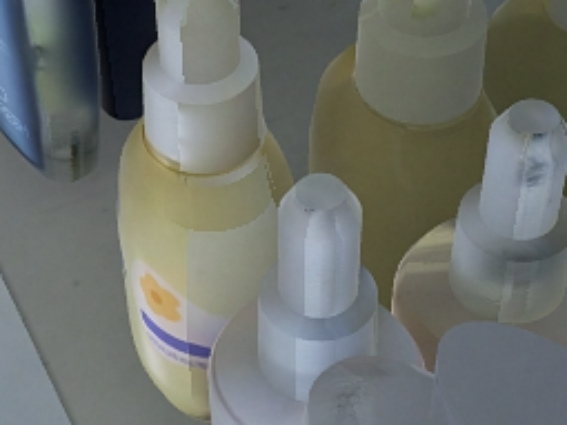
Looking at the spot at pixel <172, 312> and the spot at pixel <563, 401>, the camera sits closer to the spot at pixel <563, 401>.
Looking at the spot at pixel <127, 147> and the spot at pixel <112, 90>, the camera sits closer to the spot at pixel <127, 147>.
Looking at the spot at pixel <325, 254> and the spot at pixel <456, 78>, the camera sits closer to the spot at pixel <325, 254>.
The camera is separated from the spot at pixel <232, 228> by 31.9 cm.
